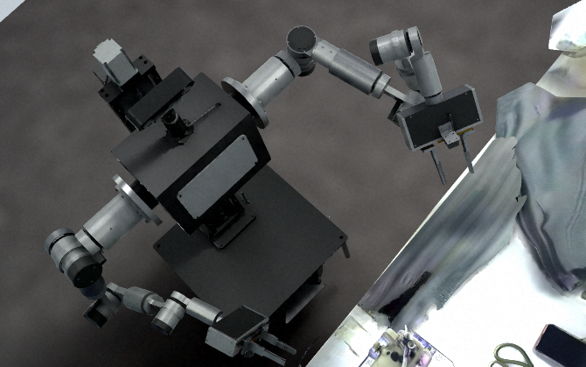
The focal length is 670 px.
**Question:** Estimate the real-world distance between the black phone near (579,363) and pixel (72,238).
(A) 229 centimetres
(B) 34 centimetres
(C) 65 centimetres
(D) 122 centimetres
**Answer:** D

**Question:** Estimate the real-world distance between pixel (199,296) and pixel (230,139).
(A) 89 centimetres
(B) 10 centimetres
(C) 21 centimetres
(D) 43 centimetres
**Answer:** A

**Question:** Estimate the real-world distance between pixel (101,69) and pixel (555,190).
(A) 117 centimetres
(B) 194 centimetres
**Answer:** A

